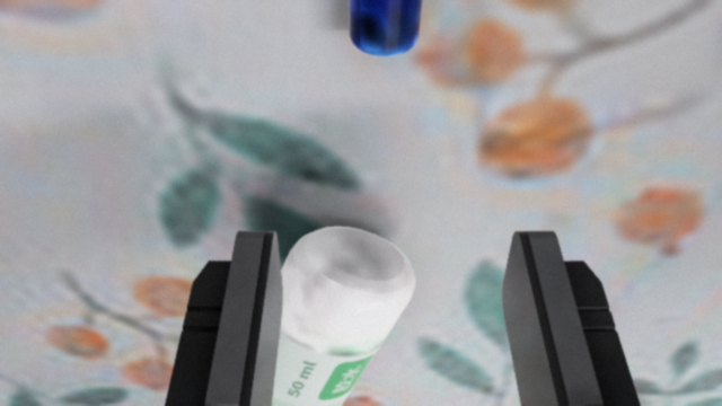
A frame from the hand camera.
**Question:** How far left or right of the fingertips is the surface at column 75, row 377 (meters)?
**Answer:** 0.111 to the left

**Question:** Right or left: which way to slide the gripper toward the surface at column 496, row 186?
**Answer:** right

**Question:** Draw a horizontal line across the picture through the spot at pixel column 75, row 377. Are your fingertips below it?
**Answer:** no

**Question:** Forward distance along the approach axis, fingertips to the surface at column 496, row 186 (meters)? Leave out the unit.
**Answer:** 0.063

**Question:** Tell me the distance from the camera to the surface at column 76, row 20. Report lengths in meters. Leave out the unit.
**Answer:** 0.174

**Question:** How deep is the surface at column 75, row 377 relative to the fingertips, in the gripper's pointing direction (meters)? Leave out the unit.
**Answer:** 0.063

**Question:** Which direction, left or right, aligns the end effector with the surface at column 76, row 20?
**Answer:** left

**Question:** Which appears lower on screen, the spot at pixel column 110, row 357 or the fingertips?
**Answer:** the spot at pixel column 110, row 357

